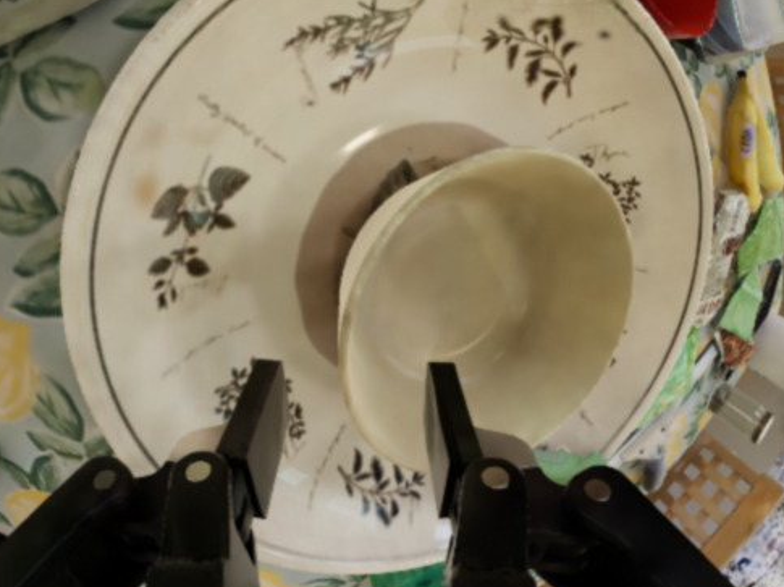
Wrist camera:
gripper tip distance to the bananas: 0.417 meters
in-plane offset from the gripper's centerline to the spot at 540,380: Right by 0.095 meters, then down by 0.057 meters
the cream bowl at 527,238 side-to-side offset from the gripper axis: Right by 0.086 meters
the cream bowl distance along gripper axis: 0.106 meters
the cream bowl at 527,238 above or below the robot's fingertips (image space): Above
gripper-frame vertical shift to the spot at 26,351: Down by 0.025 meters
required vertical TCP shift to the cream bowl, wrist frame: Up by 0.013 meters
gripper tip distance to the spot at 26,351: 0.193 meters
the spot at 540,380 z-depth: 0.203 meters
